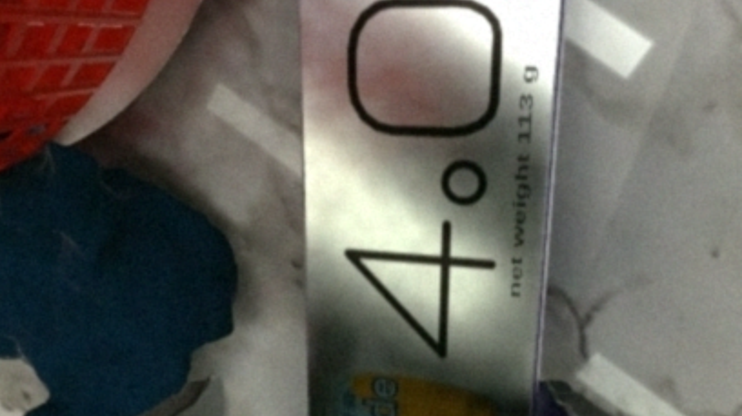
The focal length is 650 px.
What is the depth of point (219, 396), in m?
0.14
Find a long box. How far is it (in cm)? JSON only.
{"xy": [386, 6], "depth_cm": 11.1}
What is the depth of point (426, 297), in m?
0.12
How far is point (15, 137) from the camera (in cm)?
13.4
